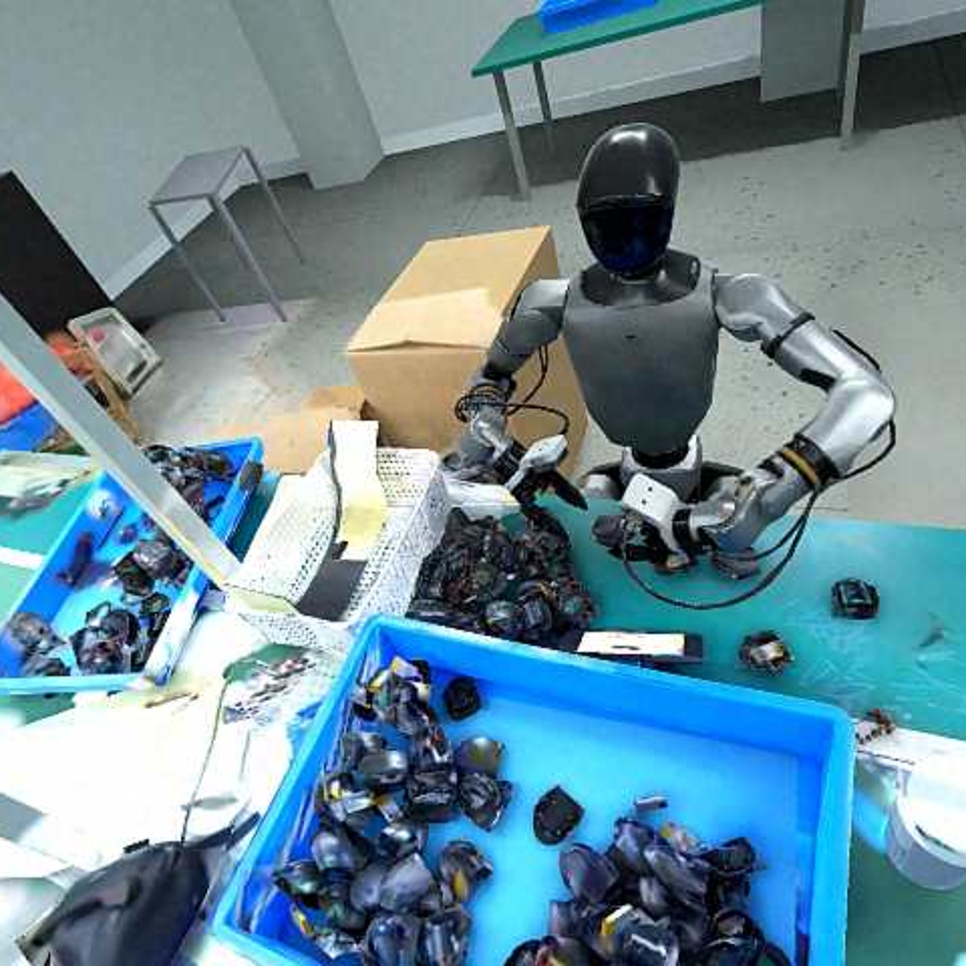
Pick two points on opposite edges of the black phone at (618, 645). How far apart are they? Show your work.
Physical size ≈ 17.8 cm
Edges: (561, 643), (703, 649)
Size in the image = √((703 - 561)² + (649 - 643)²) = 142 px
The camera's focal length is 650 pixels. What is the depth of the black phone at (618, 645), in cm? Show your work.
Depth = focal length × physical size / size in the image = 650 × 17.8 / 142 = 81.5 cm
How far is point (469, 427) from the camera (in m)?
0.930
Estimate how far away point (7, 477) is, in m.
1.795
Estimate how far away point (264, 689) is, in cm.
104.5
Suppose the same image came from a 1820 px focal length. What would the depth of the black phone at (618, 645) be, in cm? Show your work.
Depth = focal length × physical size / size in the image = 1820 × 17.8 / 142 = 228.1 cm
